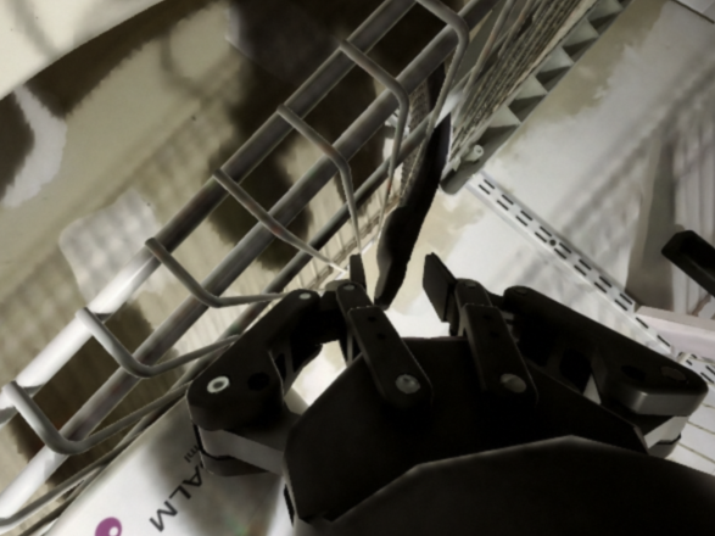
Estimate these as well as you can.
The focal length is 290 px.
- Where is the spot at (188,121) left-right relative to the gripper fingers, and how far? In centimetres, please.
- 25.9 centimetres to the left
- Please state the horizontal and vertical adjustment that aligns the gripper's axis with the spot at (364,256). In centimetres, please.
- 0.2 centimetres to the left / 8.1 centimetres down
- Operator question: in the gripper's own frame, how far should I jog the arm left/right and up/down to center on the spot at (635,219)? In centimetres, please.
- 36.1 centimetres to the right / 3.2 centimetres down
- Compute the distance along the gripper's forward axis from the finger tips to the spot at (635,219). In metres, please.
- 0.211 metres
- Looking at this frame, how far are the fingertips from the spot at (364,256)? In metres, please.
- 0.230 metres
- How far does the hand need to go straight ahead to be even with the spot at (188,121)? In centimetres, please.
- 32.9 centimetres
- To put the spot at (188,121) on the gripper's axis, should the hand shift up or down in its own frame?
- up
